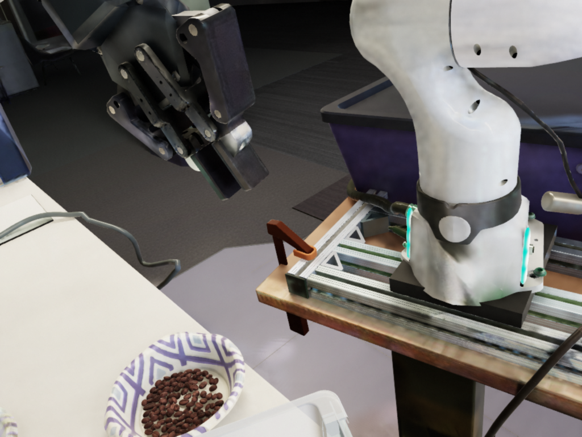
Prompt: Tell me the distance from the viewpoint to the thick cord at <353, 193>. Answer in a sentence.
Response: That's 0.923m.

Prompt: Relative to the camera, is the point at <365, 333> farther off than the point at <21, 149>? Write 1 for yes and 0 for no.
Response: 0

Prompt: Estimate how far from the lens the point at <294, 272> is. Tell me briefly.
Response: 0.745m or so.

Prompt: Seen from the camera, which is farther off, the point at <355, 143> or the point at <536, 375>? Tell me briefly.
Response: Looks like the point at <355, 143>.

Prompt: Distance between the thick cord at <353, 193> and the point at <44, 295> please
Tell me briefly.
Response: About 0.563m, straight-line.

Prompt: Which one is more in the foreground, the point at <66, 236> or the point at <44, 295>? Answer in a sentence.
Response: The point at <44, 295> is closer to the camera.

